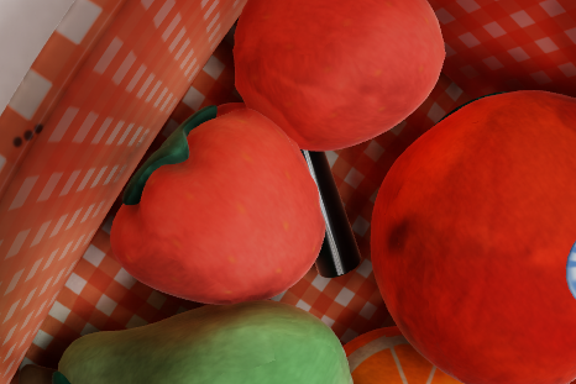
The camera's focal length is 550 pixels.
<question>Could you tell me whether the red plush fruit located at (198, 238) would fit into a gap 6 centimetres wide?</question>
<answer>Yes.</answer>
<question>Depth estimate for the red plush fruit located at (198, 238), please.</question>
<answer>About 112 millimetres.</answer>
